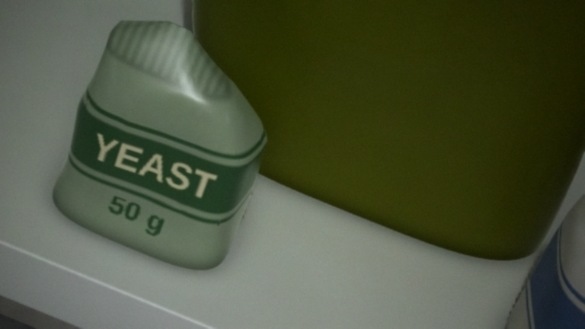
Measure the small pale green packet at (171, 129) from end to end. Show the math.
True span: about 6.0 cm
Edges: (126, 246), (203, 48)
Span in the image = sqrt((203 - 126)^2 + (246 - 48)^2) = 212 px
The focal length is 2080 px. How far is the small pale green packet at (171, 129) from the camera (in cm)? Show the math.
Distance from the camera = focal length * true span / span in the image = 2080 * 6.0 / 212 = 58.9 cm
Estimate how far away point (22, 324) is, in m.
0.917
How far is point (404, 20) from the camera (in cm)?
58.0
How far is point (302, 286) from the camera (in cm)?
58.2
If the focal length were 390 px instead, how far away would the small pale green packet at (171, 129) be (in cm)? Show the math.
Distance from the camera = focal length * true span / span in the image = 390 * 6.0 / 212 = 11.0 cm
